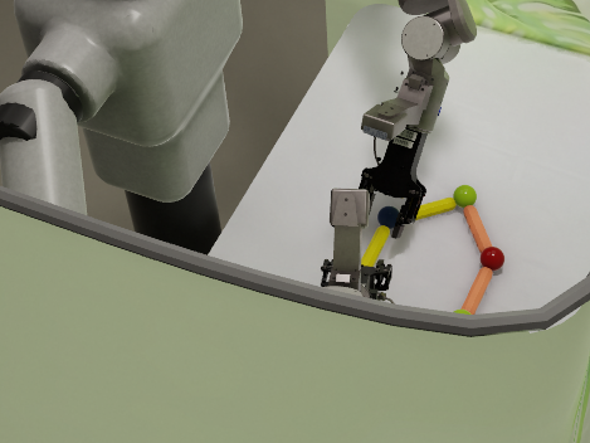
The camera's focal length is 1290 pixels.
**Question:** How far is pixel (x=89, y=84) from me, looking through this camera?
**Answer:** Around 1.46 m.

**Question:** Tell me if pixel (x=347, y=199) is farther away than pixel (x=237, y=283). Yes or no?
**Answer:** Yes.

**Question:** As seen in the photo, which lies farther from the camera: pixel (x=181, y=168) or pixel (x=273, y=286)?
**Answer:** Pixel (x=181, y=168).

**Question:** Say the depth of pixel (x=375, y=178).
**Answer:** Around 1.80 m.

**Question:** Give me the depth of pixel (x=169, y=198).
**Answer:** Around 1.75 m.

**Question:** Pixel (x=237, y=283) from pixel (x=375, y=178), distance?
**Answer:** Around 0.87 m.

